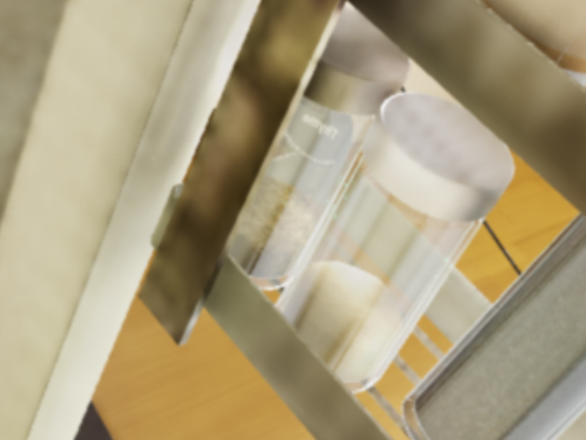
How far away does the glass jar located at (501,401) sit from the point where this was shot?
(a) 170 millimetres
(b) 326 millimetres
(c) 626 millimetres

(b) 326 millimetres

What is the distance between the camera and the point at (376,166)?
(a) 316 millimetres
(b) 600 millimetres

(a) 316 millimetres

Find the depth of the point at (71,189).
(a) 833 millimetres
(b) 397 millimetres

(b) 397 millimetres

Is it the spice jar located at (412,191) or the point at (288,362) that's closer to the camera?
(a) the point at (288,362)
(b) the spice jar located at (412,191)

(b) the spice jar located at (412,191)

